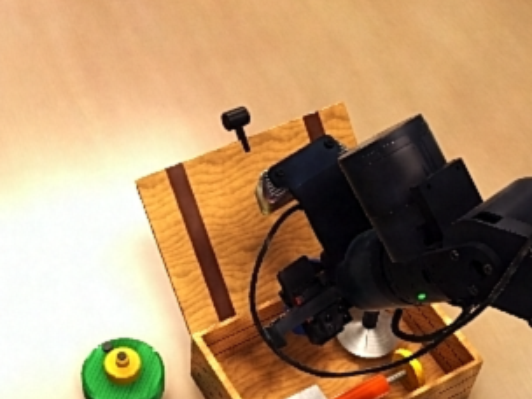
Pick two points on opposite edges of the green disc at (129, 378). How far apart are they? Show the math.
Actual size ≈ 6.8 cm
Opposite edges: (82, 378), (164, 378)
Size in pixels = 164 − 82 = 82 px
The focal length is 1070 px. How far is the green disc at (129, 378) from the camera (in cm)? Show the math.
Distance = focal length × actual size ÷ size in pixels = 1070 × 6.8 ÷ 82 = 88.7 cm
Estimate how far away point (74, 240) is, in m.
1.013
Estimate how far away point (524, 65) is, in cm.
121.2
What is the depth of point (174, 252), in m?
0.872
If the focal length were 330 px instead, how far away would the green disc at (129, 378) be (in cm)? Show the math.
Distance = focal length × actual size ÷ size in pixels = 330 × 6.8 ÷ 82 = 27.4 cm
